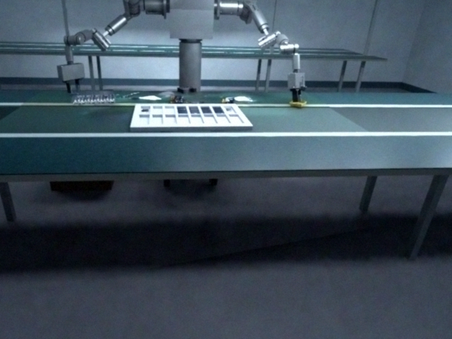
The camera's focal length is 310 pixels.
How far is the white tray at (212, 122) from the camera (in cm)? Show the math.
Actual size ≈ 54.2 cm
Opposite edges: (132, 117), (246, 117)
Size in pixels = 246 − 132 = 114 px
Depth = focal length × actual size / size in pixels = 310 × 54.2 / 114 = 147.4 cm
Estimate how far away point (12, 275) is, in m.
1.545
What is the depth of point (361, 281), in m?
1.578
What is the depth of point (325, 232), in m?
1.926
